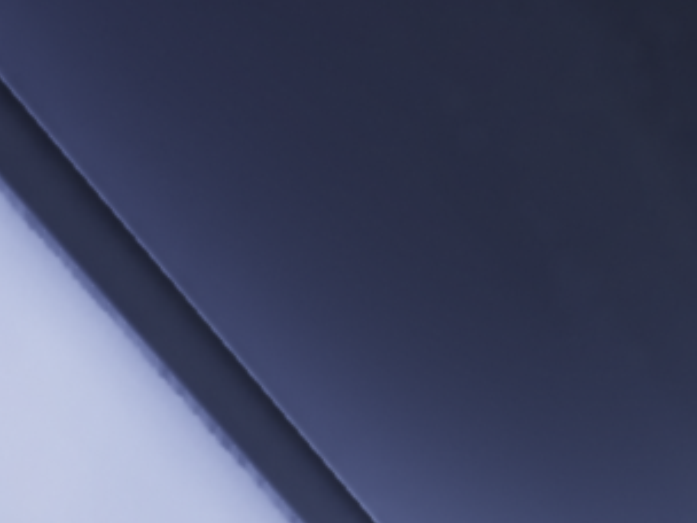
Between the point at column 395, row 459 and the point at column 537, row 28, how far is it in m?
0.053
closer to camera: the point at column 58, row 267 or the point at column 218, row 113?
point at column 218, row 113
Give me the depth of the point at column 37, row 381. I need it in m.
0.079
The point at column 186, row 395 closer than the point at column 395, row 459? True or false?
False
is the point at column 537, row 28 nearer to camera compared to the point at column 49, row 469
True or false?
True
